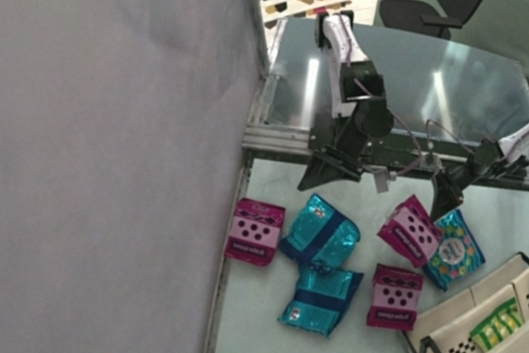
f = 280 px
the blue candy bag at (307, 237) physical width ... 6.8in
